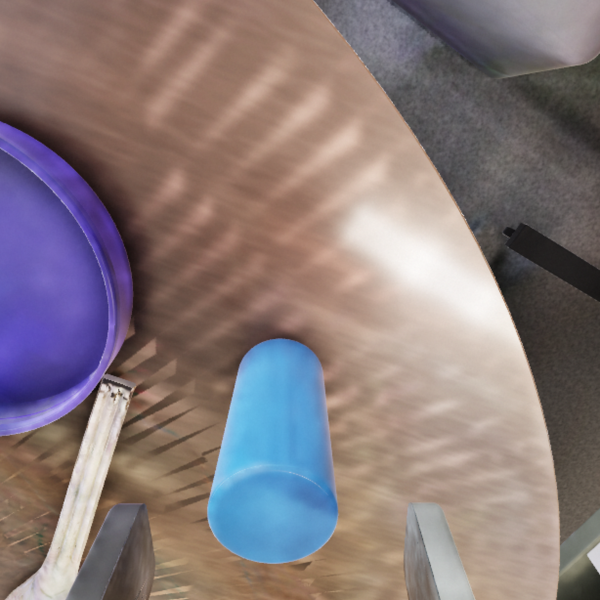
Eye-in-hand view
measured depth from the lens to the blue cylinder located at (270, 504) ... 10 centimeters
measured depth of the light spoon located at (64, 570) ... 18 centimeters
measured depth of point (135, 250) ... 14 centimeters
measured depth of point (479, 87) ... 110 centimeters
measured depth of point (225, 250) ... 14 centimeters
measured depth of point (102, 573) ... 8 centimeters
